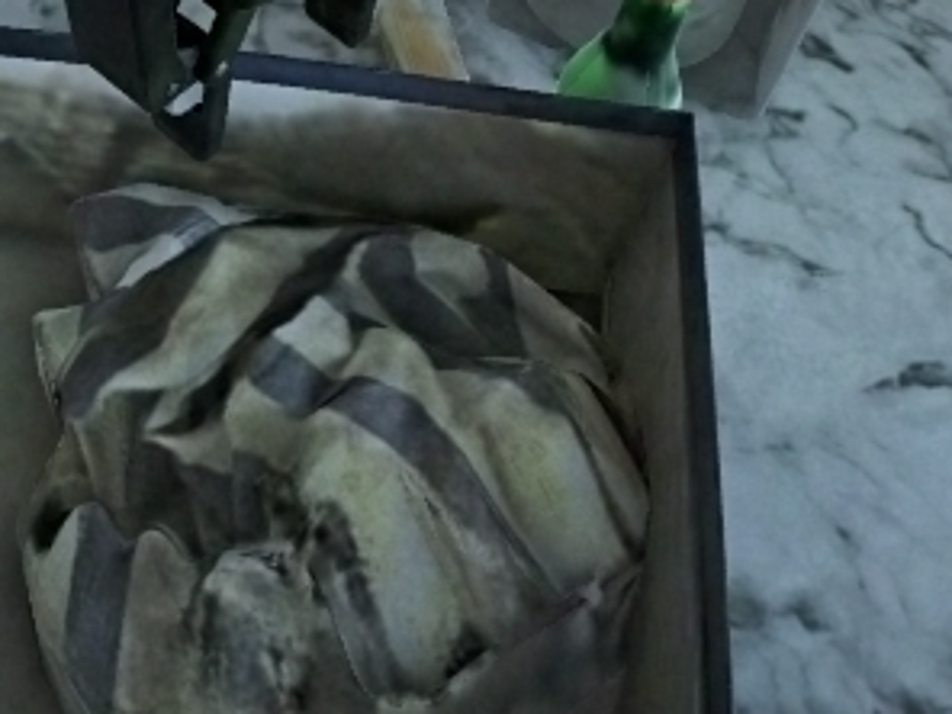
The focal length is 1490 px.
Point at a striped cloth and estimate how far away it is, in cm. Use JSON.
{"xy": [281, 422], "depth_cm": 50.8}
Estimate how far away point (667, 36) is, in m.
0.53
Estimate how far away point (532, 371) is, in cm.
51.0
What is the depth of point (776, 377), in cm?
61.9
